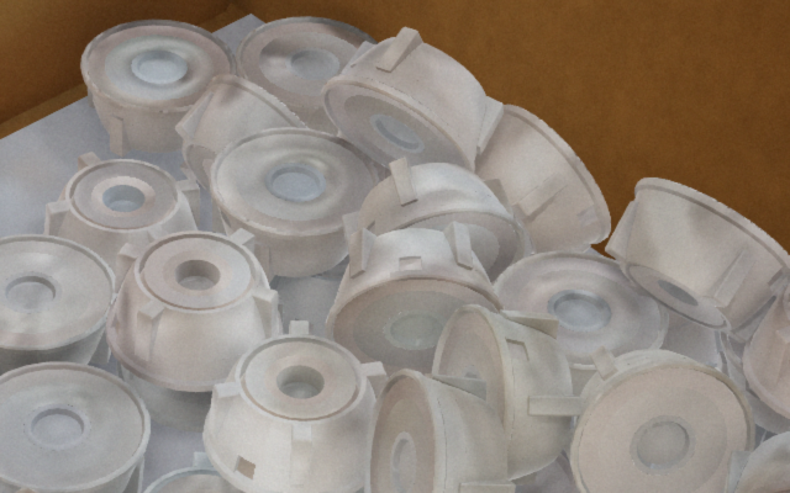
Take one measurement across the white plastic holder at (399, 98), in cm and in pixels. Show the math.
Real size ≈ 3.5 cm
Endpoints: (350, 60), (475, 156)
Size in pixels = sqrt((475 - 350)^2 + (156 - 60)^2) = 158 px
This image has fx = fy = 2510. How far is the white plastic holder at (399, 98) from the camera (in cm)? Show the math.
Distance from the camera = focal length * real size / size in pixels = 2510 * 3.5 / 158 = 55.6 cm
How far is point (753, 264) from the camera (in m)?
0.513
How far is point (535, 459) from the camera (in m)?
0.505
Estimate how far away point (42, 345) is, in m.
0.540
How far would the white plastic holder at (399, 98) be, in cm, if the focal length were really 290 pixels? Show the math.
Distance from the camera = focal length * real size / size in pixels = 290 * 3.5 / 158 = 6.4 cm
